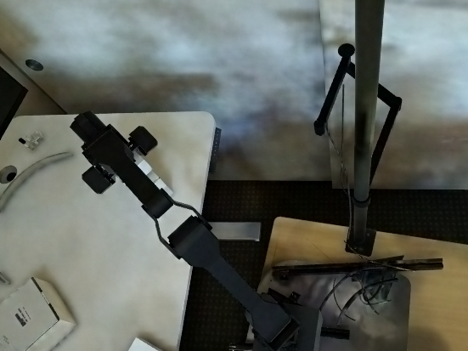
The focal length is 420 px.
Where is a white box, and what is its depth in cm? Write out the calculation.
Location: (31, 327)
Endpoints: (8, 296), (52, 347)
Size in the image = sqrt((52 - 8)**2 + (347 - 296)**2) = 67 px
True size ~ 16.8 cm
Distance from the camera = focal length * true size / size in the image = 420 * 16.8 / 67 = 105.3 cm
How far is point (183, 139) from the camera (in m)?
1.265
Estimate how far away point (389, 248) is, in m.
1.206
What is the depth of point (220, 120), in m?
1.697
